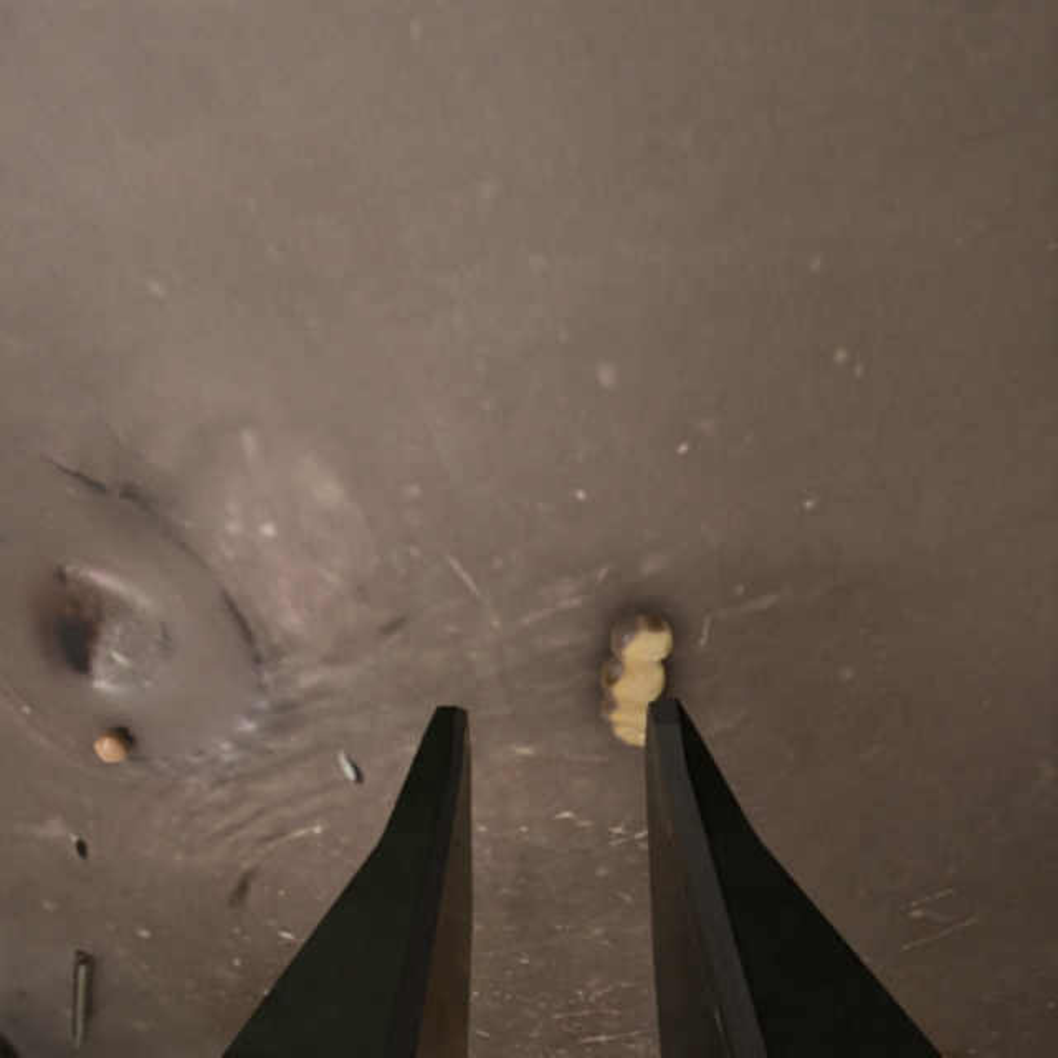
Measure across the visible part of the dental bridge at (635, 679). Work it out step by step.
True size ≈ 1.4 cm
Opposite edges: (601, 672), (664, 685)
Size in the image = √((664 - 601)² + (685 - 672)²) = 64 px
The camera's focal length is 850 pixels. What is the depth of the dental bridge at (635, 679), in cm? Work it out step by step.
Depth = focal length × true size / size in the image = 850 × 1.4 / 64 = 18.6 cm
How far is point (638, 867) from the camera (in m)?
0.23
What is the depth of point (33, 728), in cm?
21.5
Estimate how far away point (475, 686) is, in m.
0.21
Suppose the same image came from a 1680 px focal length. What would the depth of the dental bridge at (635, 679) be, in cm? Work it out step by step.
Depth = focal length × true size / size in the image = 1680 × 1.4 / 64 = 36.8 cm
